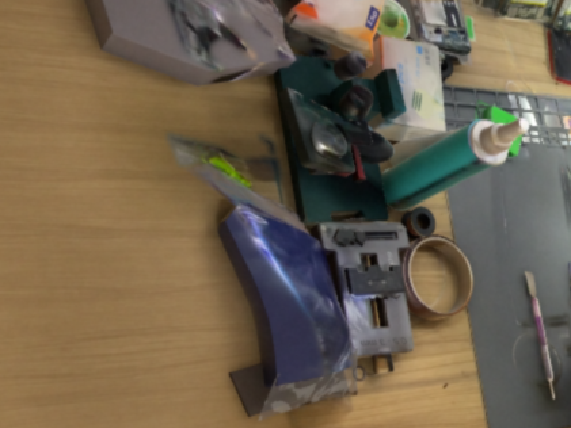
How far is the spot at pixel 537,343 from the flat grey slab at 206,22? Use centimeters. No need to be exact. roughly 48 cm
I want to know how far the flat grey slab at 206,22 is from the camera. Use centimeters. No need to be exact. Looks like 78 cm.
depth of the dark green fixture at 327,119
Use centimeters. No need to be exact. Roughly 75 cm.
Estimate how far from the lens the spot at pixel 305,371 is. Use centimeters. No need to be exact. Looks like 73 cm.
